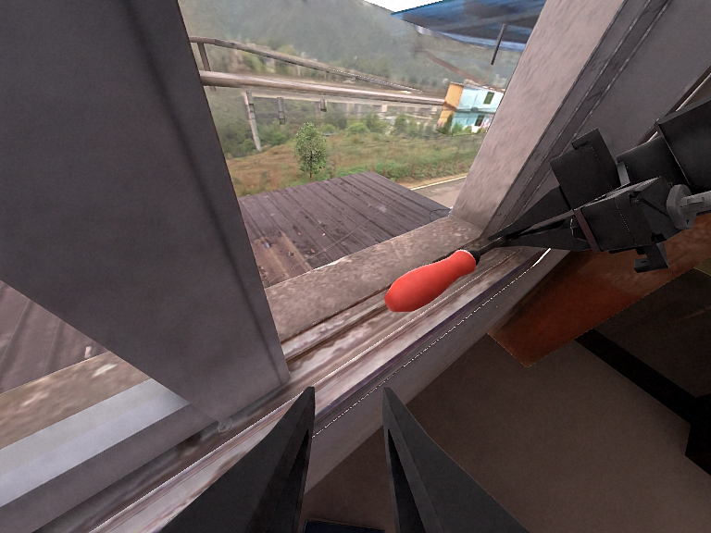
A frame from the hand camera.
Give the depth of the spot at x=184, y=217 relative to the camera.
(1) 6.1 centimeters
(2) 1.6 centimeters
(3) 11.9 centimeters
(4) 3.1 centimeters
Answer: 1
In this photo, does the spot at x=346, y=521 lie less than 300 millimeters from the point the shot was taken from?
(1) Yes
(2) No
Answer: 2
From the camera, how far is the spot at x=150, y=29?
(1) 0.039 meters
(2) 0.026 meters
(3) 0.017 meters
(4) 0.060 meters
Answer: 1
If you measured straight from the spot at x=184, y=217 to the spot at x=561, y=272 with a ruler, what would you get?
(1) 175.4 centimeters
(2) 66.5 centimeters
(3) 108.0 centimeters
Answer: 3
